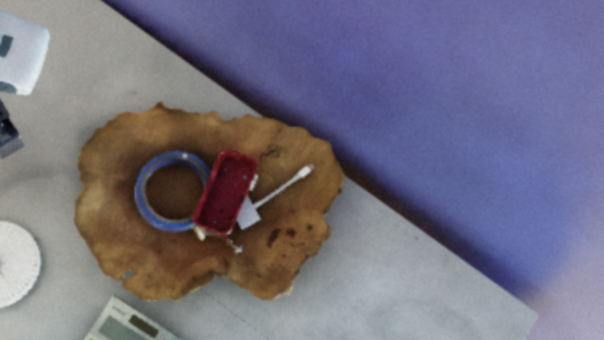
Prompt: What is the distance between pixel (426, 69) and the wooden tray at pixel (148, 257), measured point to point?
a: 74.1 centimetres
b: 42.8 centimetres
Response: b

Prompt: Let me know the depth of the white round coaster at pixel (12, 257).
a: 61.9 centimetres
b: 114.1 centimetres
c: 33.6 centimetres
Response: b

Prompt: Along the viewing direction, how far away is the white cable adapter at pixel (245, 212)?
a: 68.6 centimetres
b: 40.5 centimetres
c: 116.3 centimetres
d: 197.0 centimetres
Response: c

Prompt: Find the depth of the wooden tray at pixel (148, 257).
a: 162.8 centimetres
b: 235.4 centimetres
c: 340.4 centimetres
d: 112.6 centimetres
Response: d

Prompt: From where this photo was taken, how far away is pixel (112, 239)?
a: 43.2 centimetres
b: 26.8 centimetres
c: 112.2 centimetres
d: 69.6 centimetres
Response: c

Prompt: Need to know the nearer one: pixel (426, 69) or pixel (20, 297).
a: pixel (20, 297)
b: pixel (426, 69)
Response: b

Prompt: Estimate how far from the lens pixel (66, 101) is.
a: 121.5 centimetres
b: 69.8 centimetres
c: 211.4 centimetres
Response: a

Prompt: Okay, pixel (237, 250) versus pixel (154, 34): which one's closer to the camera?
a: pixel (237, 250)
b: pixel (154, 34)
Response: a

